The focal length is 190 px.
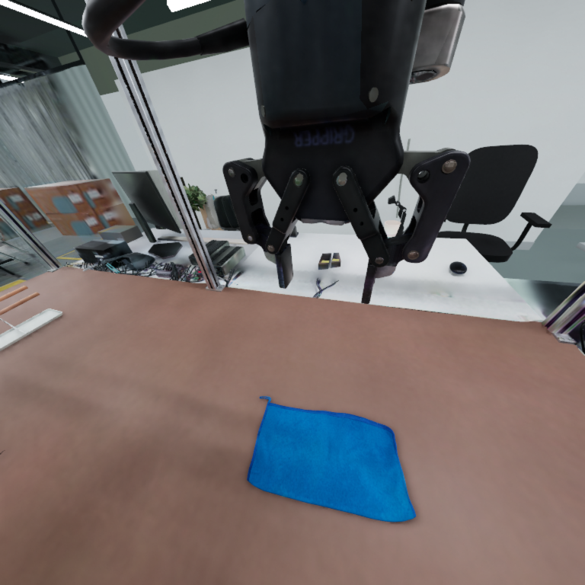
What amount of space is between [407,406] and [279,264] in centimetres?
50.0

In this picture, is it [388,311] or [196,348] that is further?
[388,311]

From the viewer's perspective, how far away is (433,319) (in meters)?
0.658

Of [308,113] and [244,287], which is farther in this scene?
[244,287]

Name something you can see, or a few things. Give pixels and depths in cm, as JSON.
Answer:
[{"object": "long white strip", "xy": [19, 330], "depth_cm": 76.5}, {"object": "blue towel", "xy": [356, 472], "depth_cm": 37.3}]

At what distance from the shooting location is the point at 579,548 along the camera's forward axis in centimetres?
29.1

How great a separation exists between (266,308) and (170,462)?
0.490 metres

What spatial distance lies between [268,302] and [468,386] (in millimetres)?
654

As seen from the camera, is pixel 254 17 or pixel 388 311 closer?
pixel 254 17

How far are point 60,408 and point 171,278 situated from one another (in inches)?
24.54

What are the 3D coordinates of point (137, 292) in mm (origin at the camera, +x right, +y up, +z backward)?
(-747, 2, -934)

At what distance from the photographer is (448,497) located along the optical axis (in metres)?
0.341

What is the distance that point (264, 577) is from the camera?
0.958 ft

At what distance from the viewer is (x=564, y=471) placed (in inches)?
13.99

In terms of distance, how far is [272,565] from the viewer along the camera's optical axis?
300 mm

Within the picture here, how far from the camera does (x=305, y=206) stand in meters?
0.130

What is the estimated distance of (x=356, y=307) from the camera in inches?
28.79

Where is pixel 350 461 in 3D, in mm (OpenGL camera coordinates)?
(114, -335, -385)
